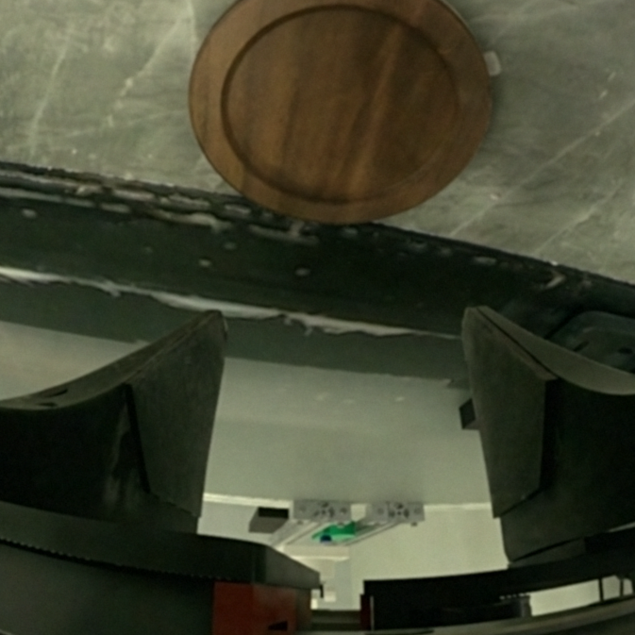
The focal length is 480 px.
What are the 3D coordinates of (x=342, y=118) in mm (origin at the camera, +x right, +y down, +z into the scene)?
(7, -59, 133)

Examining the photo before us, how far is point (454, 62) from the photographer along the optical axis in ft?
0.38

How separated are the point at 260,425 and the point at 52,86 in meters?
0.28

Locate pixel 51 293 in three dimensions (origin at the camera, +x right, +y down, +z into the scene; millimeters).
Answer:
(-133, -10, 214)

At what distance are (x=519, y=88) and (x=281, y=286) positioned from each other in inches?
4.95

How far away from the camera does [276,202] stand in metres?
0.16

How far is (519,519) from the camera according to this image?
0.334 feet

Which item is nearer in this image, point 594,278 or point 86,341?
point 594,278

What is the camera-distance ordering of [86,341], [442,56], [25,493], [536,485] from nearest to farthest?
1. [25,493]
2. [536,485]
3. [442,56]
4. [86,341]

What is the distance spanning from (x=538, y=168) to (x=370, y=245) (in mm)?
71

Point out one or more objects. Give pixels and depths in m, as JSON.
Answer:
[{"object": "dark brown wooden coaster", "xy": [296, 99], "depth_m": 0.128}]

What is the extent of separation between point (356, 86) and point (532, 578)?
0.414 feet

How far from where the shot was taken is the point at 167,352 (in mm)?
109

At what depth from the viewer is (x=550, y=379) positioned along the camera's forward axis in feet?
0.27

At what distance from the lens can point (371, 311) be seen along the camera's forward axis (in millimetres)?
223

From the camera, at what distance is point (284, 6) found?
0.338 feet

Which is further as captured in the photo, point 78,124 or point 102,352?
point 102,352

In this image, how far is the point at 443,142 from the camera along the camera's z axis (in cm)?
13.9
